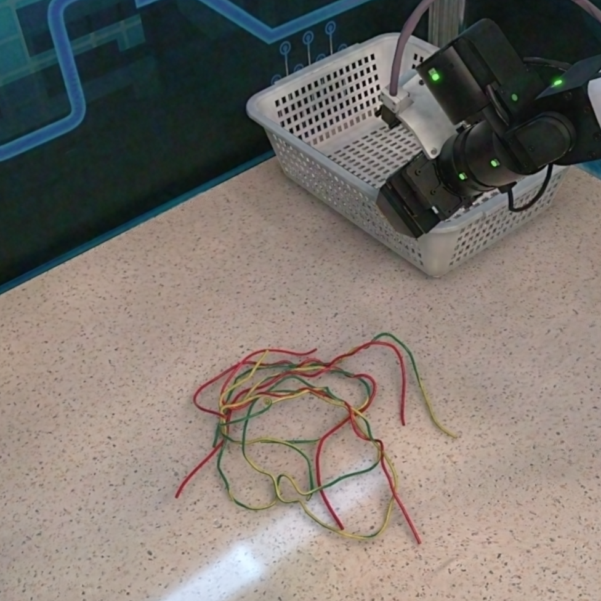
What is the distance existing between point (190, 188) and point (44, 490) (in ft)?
1.575

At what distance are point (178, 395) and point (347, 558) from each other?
0.255 meters

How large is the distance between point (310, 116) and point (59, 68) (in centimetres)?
33.1

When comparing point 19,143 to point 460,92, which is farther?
point 19,143

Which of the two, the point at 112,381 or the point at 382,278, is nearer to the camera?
the point at 112,381

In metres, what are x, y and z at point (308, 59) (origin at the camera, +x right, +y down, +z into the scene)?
(0.010, -0.313, 1.233)

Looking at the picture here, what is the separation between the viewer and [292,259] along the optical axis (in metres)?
1.091

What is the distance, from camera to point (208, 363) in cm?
98.0

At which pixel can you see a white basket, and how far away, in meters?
(441,247), 0.993 meters

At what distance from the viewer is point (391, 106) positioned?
834mm

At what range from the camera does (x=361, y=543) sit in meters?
0.811

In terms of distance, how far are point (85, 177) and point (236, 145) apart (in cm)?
21.6

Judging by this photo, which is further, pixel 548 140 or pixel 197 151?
pixel 197 151

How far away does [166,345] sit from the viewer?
39.51 inches

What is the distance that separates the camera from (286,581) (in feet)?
2.589

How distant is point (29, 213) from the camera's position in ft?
3.550

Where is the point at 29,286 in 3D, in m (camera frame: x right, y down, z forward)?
(-0.312, -0.017, 1.088)

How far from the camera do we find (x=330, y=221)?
113.8 cm
